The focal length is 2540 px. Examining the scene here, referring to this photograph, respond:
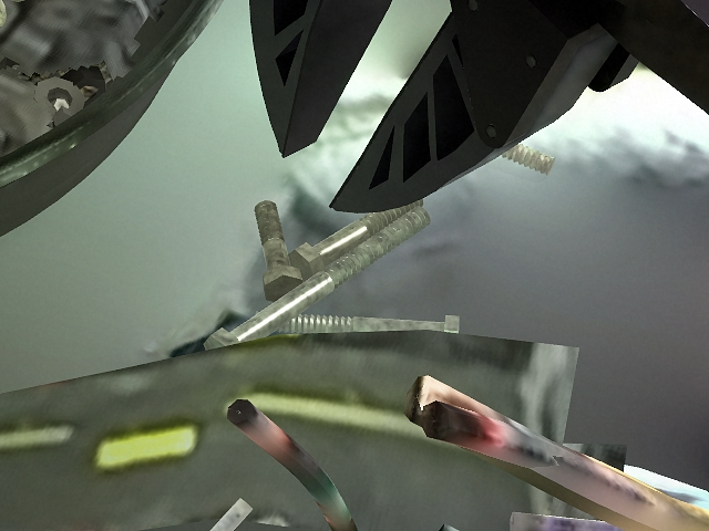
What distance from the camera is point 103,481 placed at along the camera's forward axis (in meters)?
0.438

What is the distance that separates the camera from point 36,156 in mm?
544

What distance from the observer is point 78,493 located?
1.435ft

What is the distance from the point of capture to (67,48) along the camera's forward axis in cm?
59.8

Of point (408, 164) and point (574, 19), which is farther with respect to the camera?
point (408, 164)

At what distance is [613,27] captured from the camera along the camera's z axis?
448 millimetres

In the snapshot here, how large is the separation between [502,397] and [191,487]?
0.057m

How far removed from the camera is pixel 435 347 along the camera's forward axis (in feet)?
1.471

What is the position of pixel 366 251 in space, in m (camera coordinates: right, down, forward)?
(0.003, -0.003, 0.593)

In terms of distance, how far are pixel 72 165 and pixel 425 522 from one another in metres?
0.181

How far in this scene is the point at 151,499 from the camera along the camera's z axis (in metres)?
0.432

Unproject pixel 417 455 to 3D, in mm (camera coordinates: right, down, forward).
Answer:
(11, 32, 434)

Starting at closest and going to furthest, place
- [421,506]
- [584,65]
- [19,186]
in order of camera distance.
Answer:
[421,506] → [584,65] → [19,186]

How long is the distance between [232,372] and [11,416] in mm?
41

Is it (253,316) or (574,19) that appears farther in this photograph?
(253,316)

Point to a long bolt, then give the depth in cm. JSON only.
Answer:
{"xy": [242, 333], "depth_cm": 57.2}

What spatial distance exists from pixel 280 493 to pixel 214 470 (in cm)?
1.3

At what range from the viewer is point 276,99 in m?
0.522
